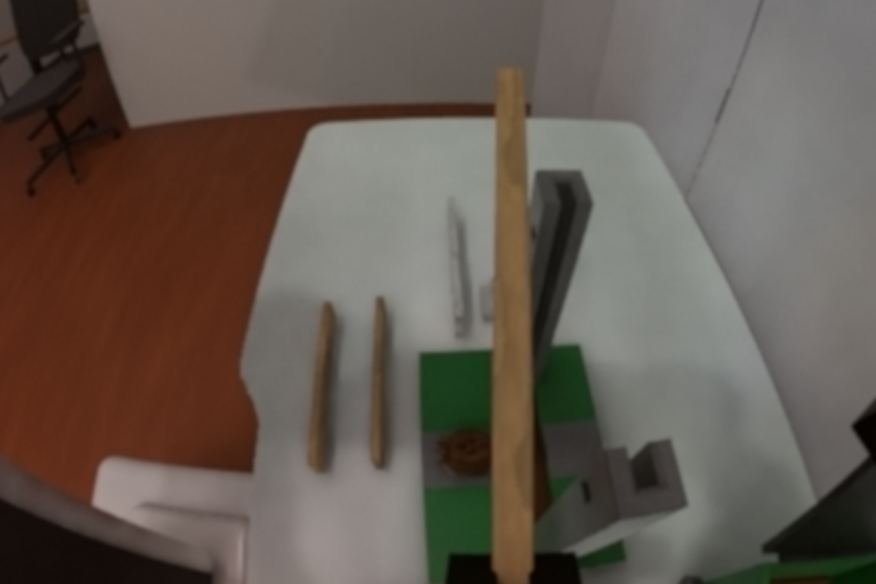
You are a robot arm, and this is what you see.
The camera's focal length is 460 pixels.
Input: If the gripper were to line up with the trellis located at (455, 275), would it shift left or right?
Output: left
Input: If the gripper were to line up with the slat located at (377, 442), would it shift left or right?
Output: left
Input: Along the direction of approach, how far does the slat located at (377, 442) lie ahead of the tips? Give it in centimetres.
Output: around 22.4 centimetres
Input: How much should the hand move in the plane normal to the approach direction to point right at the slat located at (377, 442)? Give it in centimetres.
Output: left by 9.1 centimetres / down by 10.1 centimetres
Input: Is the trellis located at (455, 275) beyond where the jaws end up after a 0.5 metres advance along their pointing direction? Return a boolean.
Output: false
